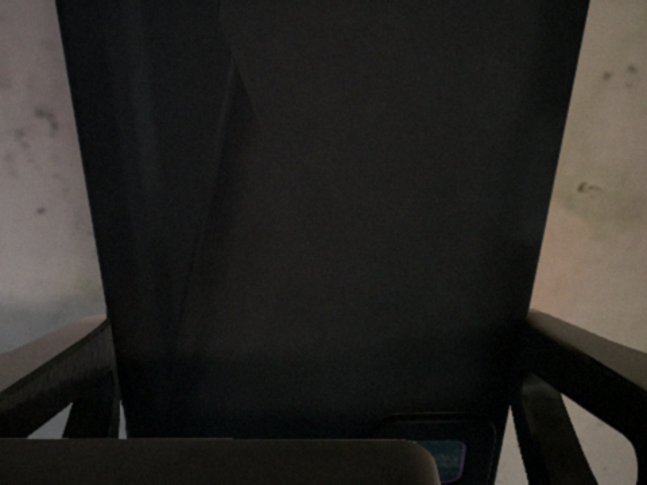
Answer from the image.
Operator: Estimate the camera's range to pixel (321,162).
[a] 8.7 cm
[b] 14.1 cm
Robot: [b] 14.1 cm
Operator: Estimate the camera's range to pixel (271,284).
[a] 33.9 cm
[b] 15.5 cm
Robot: [b] 15.5 cm
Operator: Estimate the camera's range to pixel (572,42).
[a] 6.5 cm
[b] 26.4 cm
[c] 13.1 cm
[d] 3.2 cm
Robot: [c] 13.1 cm
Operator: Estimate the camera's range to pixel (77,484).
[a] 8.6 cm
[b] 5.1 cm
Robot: [a] 8.6 cm
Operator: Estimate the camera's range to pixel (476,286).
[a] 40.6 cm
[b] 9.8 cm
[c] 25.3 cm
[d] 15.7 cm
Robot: [d] 15.7 cm
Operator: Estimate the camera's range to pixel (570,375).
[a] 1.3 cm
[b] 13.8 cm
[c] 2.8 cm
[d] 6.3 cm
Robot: [b] 13.8 cm
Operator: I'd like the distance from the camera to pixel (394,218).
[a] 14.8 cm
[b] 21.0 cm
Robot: [a] 14.8 cm
